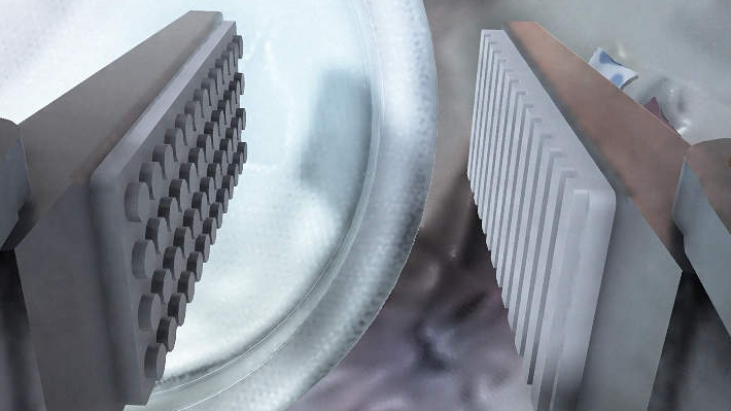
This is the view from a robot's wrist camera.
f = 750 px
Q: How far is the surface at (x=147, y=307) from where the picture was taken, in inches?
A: 2.4 inches
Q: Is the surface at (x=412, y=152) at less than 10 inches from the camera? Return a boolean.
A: true
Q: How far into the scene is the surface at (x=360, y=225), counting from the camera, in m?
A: 0.131 meters
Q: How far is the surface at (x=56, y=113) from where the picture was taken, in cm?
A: 6.4 centimeters
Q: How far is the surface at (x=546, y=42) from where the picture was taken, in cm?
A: 9.2 centimeters
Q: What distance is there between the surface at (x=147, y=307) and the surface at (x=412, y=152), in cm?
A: 7.5 centimeters
